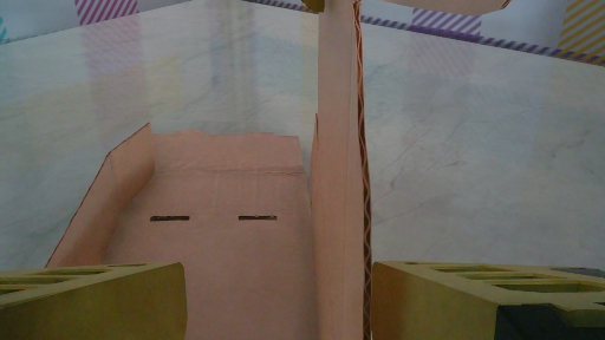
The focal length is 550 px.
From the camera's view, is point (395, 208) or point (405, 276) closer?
point (405, 276)

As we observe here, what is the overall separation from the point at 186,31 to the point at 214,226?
0.386 meters

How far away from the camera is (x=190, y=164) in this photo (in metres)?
0.322

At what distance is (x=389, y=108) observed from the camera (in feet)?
1.364

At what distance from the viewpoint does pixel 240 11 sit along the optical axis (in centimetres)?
68.7

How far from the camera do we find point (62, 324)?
5.4cm

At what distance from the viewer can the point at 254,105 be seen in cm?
41.9

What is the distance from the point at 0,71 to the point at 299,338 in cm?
41.5

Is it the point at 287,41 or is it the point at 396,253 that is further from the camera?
the point at 287,41

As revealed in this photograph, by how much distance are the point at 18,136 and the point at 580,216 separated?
0.354 meters

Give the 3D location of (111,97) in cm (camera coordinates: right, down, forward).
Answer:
(-15.2, -5.8, 43.4)

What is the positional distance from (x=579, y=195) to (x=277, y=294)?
187 millimetres

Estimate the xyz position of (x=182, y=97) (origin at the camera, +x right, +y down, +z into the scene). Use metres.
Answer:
(-0.095, -0.058, 0.434)

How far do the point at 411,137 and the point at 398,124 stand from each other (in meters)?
0.022

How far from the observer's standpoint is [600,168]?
13.15 inches

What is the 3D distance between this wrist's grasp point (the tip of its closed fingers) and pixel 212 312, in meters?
0.127

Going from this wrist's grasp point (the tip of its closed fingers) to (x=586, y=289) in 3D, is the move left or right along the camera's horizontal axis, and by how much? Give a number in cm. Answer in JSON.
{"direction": "right", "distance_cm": 3.4}

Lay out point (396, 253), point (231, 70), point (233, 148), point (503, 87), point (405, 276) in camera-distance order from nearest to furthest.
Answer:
point (405, 276), point (396, 253), point (233, 148), point (503, 87), point (231, 70)

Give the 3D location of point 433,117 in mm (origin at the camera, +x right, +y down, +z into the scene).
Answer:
(96, -39, 400)

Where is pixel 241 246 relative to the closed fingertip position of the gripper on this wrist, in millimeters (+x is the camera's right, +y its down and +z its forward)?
(-24, 13, 156)

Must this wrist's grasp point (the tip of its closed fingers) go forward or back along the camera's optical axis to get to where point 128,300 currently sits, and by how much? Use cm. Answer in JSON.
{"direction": "back", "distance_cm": 3.2}

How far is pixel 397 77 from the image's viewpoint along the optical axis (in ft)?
1.560

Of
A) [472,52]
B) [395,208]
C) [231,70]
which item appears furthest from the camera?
[472,52]

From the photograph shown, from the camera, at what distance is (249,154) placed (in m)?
0.333

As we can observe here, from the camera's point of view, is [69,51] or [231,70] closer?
[231,70]

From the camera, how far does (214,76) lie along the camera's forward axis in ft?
1.567

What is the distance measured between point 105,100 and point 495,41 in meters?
0.440
